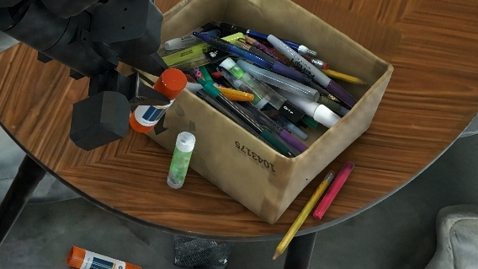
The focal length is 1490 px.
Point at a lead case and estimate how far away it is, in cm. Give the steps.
Position in the image: (277, 97)
Endpoints: (242, 75), (282, 104)
Span in pixels = sqrt((282 - 242)^2 + (104 - 75)^2) = 49 px
True span: about 5.5 cm
Depth = focal length * true span / span in pixels = 1490 * 5.5 / 49 = 167.2 cm
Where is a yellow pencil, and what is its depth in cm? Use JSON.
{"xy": [299, 223], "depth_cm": 160.2}
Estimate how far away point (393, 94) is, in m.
1.765
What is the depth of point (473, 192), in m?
2.295
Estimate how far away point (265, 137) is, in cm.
162.4
